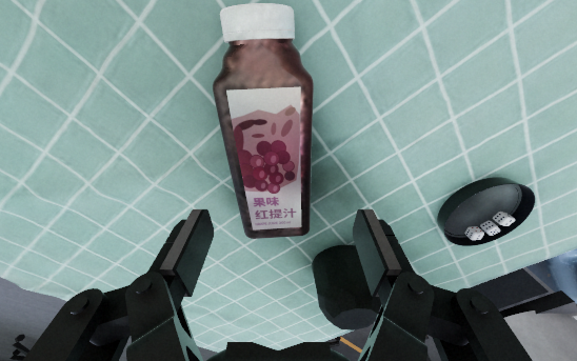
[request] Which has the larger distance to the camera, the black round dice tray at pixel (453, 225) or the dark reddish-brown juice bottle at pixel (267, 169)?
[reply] the black round dice tray
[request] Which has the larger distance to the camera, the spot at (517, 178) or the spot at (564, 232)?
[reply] the spot at (564, 232)
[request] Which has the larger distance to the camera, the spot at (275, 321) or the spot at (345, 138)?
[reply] the spot at (275, 321)
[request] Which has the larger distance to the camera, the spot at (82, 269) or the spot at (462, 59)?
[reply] the spot at (82, 269)
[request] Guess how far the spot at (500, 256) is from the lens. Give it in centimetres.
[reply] 26.1 centimeters
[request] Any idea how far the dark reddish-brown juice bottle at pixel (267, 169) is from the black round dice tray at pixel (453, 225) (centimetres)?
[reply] 22.1 centimeters
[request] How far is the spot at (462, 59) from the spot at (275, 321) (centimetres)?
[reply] 40.4 centimeters
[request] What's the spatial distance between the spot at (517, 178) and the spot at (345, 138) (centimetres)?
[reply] 18.1 centimeters
